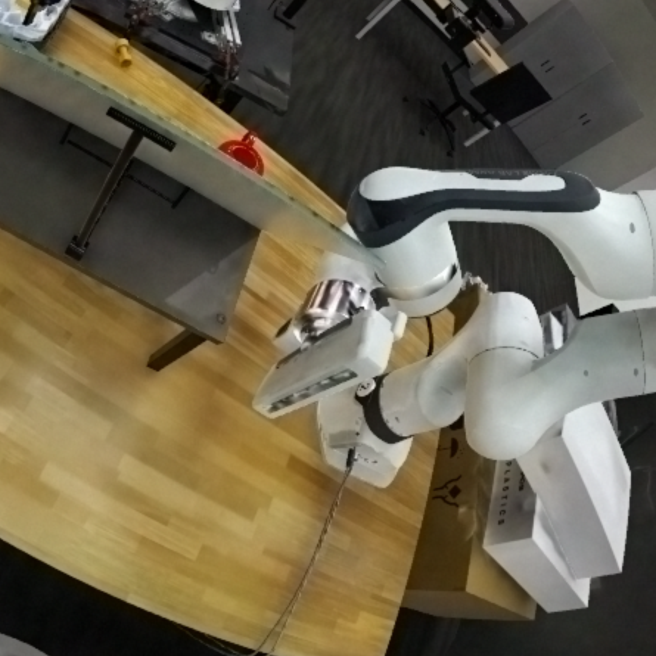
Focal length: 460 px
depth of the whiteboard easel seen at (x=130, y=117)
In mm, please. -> 251
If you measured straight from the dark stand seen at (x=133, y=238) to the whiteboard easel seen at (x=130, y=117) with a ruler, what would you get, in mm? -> 233
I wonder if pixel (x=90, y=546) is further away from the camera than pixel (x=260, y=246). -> No
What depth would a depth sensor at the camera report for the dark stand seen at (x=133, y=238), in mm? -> 463
